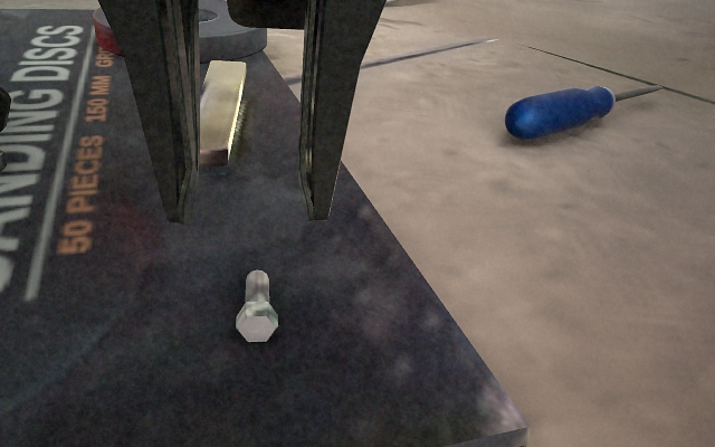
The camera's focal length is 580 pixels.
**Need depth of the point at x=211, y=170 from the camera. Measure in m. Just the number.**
0.209

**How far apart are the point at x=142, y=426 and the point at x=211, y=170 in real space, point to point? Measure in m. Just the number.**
0.111

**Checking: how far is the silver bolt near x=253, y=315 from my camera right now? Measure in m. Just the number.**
0.134

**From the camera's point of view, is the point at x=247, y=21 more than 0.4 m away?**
no

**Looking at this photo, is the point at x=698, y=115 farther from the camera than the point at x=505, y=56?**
no

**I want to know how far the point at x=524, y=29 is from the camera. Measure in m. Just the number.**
0.463

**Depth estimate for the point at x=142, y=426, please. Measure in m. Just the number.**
0.116

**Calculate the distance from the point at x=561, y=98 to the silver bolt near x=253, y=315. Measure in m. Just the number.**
0.194

